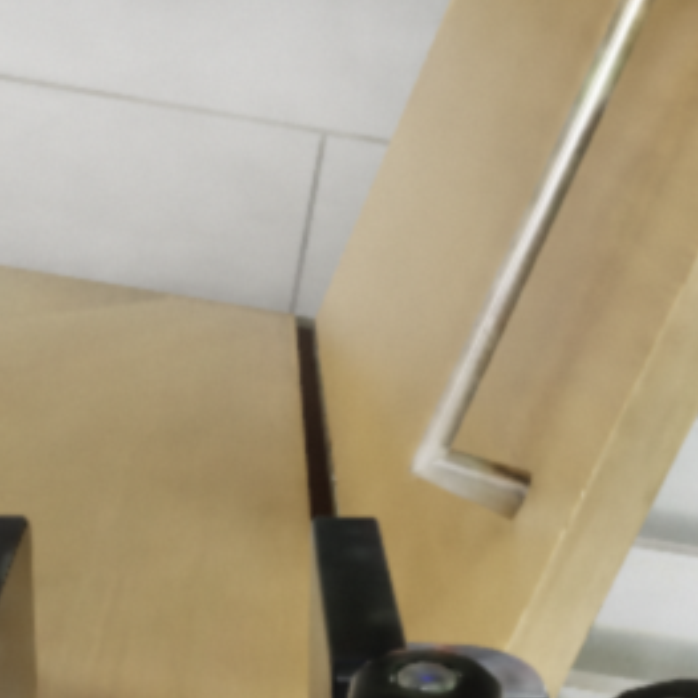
Taking 100 centimetres as the threshold, is the wooden cupboard door at [593, 27] beyond it from the camera? Yes or no? -> No
Would you say the spot at [17, 6] is behind the spot at [640, 83], depth-wise, from the camera's view? Yes or no? -> Yes
What's the distance from my viewpoint to the spot at [171, 625] (centimeters)? -> 59.5
How do the spot at [678, 468] and the spot at [346, 388] compare, which is closer to the camera? -> spot at [346, 388]
How much distance separates the camera from the spot at [394, 619] (centimeters)? -> 14.1
Does the spot at [356, 500] sit beyond the 48 centimetres mark from the camera? Yes or no? -> Yes
